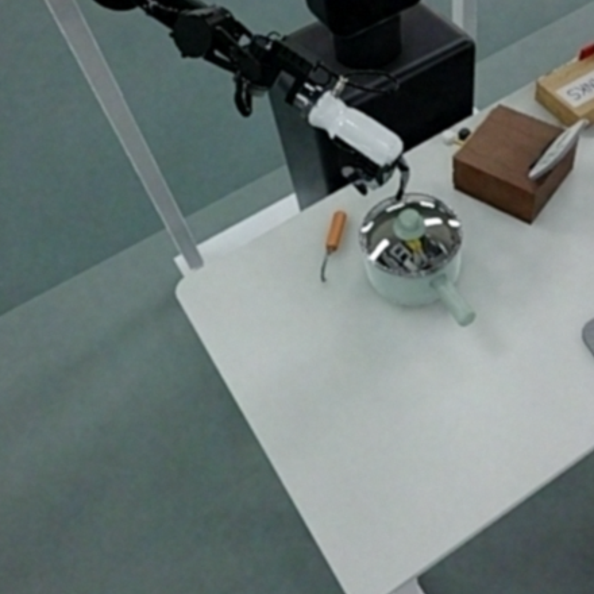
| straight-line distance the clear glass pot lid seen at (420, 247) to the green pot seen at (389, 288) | 0.09 metres |
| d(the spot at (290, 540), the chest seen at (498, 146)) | 1.13 metres |
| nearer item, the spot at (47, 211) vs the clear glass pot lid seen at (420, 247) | The clear glass pot lid seen at (420, 247) |
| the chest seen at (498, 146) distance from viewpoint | 1.18 metres |
